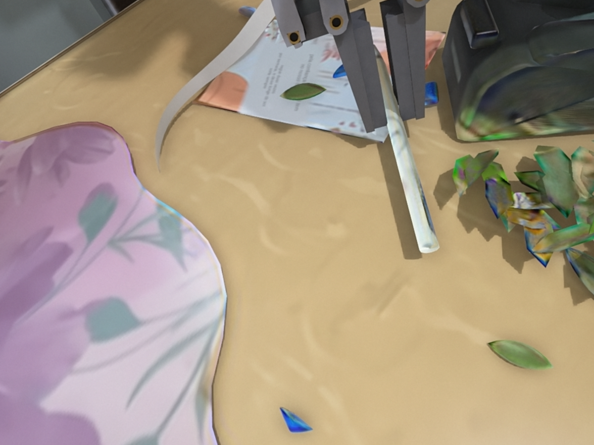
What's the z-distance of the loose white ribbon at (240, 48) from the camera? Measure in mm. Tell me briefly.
Somewhere near 266 millimetres.
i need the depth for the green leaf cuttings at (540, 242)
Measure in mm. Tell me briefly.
155 millimetres or so.
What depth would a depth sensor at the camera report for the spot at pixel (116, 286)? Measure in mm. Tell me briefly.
Around 200 millimetres.
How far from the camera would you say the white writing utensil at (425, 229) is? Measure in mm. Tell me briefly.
The depth is 164 millimetres.
